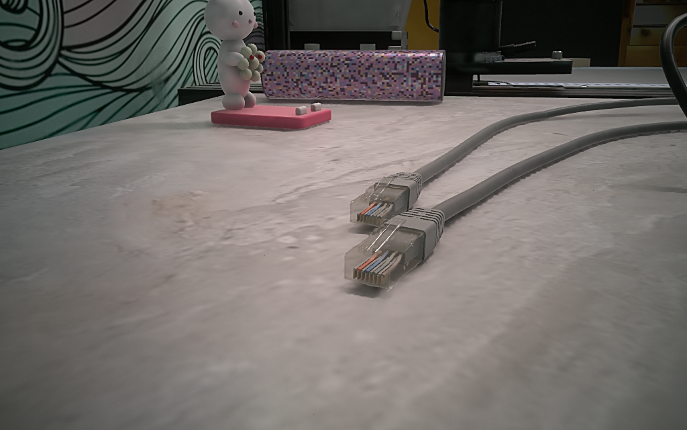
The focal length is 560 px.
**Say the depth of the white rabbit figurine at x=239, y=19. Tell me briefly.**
Roughly 368 mm from the viewpoint.

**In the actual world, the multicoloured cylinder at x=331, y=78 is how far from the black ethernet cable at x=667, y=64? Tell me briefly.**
They're about 307 mm apart.

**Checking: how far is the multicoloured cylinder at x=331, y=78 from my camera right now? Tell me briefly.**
497 mm from the camera.

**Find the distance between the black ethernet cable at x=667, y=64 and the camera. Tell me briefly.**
Its depth is about 233 mm.

